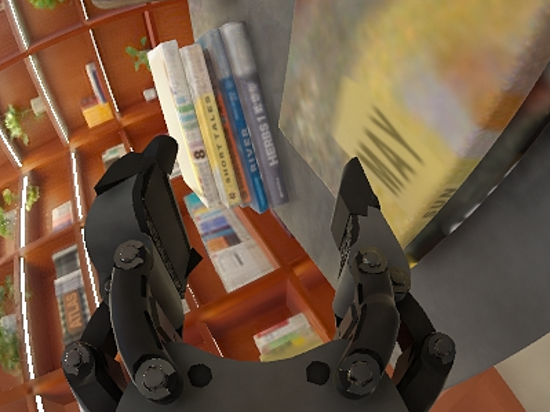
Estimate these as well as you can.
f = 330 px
Depth reading at the pale yellow book at pixel (218, 164)? In centimeters, please. Use a full sentence.
Answer: The pale yellow book at pixel (218, 164) has a depth from the camera of 38.0 centimetres.
Which object, the spot at (338, 134) or the spot at (217, 178), has more distance to the camera? Use a full sentence.
Answer: Depth comparison of the spot at (338, 134) and the spot at (217, 178): the farther is the spot at (217, 178).
What's the camera's distance to the spot at (407, 240)? In centimeters, please. Use a full sentence.
Answer: Looking through the camera, the spot at (407, 240) is about 19.5 centimetres away.
Depth to the blue book at pixel (251, 171), please. In centimeters, please. Use a full sentence.
Answer: Relative to the camera, the blue book at pixel (251, 171) sits at a depth of 39.6 centimetres.
I want to know how far the blue book at pixel (251, 171) is from the pale yellow book at pixel (218, 164). In centimeters, please. Use a full sentence.
Answer: The straight-line distance between the blue book at pixel (251, 171) and the pale yellow book at pixel (218, 164) is 4.2 centimetres.
nearer the camera? the spot at (297, 117) or the spot at (266, 88)
Use a full sentence.
Answer: Checking the spot at (297, 117) against the spot at (266, 88), the one with less depth is the spot at (297, 117).
How much distance separates the camera from the spot at (188, 382)? In centimeters, please. Tell me briefly.
Answer: The spot at (188, 382) is at a depth of 6.2 centimetres.
Distance from camera to the spot at (506, 363): does it exceed 200 centimetres? Reply YES or NO.
Answer: NO
